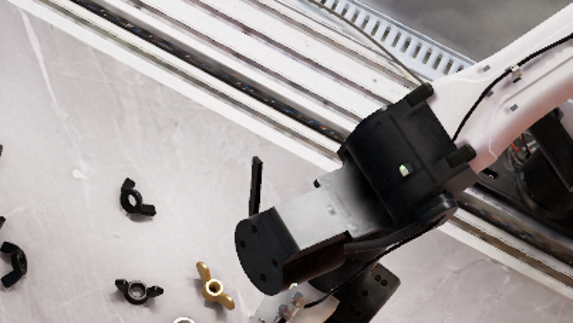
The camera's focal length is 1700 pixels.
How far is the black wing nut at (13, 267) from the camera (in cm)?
149.3
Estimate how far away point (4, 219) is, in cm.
142.8
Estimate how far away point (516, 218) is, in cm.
153.1
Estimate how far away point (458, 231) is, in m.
1.532
